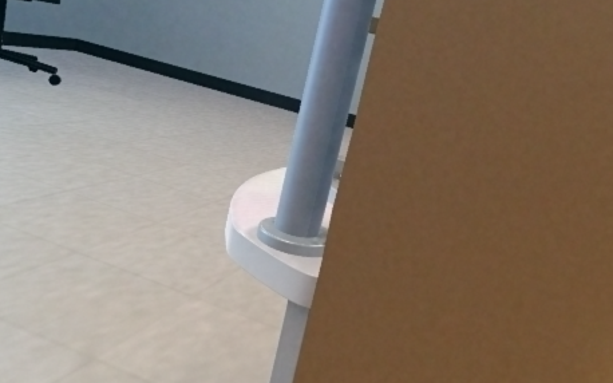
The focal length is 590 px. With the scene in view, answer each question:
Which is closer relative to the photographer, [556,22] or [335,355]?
[556,22]

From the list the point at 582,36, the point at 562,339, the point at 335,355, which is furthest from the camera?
the point at 335,355

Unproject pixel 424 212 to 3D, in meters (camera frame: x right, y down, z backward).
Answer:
(0.048, 0.008, -0.240)

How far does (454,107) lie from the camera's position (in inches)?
8.99

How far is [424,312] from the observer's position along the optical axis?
247 mm

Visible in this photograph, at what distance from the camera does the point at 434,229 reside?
239 mm

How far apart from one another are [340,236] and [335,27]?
9.6 cm

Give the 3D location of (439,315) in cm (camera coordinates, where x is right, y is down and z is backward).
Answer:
(5.5, 5.1, -24.5)

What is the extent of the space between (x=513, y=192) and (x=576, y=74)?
5.0 cm

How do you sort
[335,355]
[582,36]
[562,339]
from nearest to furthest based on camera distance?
1. [582,36]
2. [562,339]
3. [335,355]

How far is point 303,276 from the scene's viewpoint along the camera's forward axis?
0.270 m

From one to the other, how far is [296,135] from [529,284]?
0.127 metres

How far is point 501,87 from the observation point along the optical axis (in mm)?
221

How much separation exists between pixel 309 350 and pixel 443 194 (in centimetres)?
9.4

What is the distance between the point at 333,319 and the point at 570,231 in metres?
0.106

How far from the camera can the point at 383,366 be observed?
0.258 m

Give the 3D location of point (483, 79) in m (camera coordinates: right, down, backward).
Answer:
(0.068, -0.043, -0.222)

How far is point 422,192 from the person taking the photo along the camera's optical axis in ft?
0.783

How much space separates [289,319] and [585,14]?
0.180 metres

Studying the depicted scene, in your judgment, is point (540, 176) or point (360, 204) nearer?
point (540, 176)

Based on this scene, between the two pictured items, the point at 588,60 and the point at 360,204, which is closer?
the point at 588,60

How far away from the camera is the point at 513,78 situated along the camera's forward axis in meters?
0.218

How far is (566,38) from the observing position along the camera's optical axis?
8.24 inches
